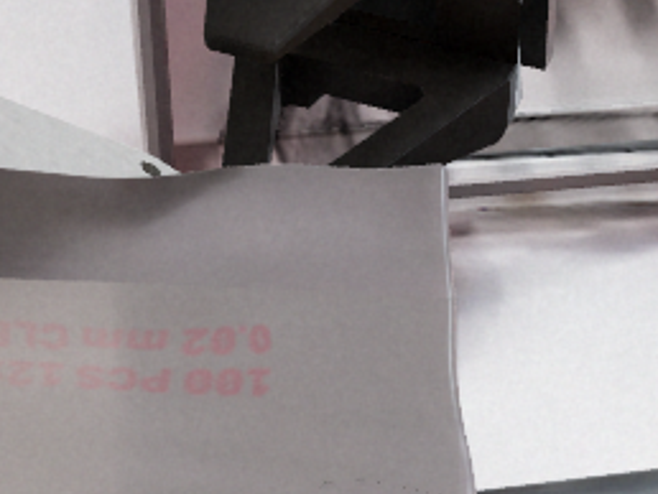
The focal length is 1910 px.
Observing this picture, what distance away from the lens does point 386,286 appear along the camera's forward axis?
1.129 ft

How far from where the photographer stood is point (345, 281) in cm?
34.5

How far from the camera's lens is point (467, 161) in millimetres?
1400

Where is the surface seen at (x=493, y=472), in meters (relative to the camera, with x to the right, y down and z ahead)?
(0.106, 0.146, 1.253)

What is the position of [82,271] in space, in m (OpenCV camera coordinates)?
(-0.045, 0.004, 0.348)

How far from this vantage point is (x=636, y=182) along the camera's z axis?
1.466 metres

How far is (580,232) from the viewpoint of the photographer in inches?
56.27

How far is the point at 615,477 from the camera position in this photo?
12.76 inches

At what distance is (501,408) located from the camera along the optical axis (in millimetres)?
1295

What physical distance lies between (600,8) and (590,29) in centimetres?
2.9

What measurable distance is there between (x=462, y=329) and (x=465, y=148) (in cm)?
91.7

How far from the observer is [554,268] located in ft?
4.593

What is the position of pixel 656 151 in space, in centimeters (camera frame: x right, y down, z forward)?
(23.7, -7.0, 141.2)

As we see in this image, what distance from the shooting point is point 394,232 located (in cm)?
35.5
